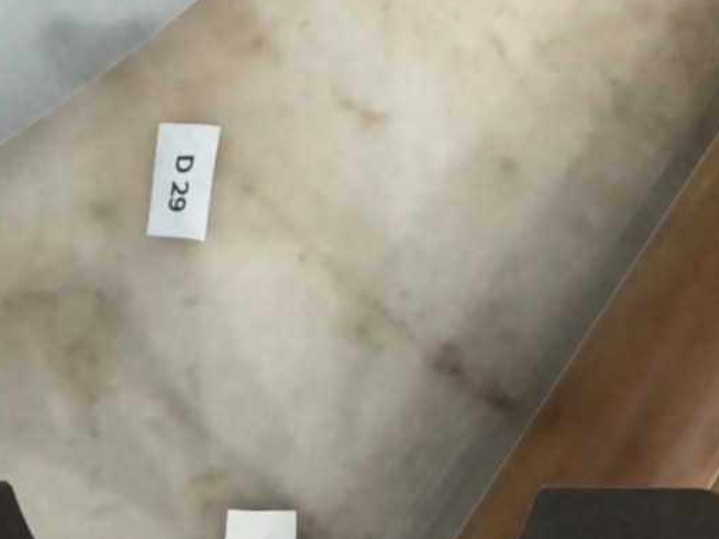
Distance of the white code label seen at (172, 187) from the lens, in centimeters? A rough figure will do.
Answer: I'd say 15 cm.
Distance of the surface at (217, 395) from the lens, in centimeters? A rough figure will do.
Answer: I'd say 15 cm.
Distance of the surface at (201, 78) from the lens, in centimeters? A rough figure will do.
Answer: I'd say 15 cm.
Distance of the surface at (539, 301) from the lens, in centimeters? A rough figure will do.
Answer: I'd say 17 cm.
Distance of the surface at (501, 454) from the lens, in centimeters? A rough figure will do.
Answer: I'd say 17 cm.
